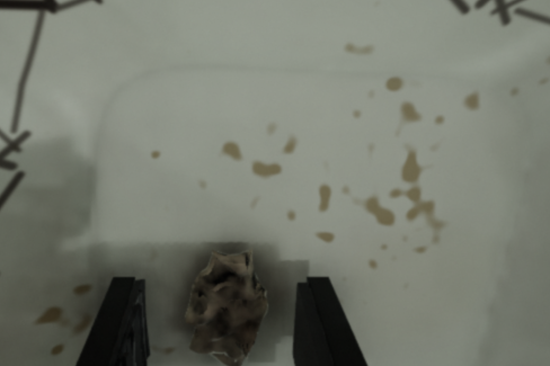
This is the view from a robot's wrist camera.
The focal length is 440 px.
Input: What tool-frame translation puts the tip on the spot at <331, 155>?
Output: right by 3.2 centimeters, then up by 4.9 centimeters, then forward by 1.1 centimeters
Input: The spot at <291, 101> - right of the hand or not? True or false?
Output: true
Input: Estimate the camera's range to the spot at <291, 101>.
Output: 12.2 centimeters
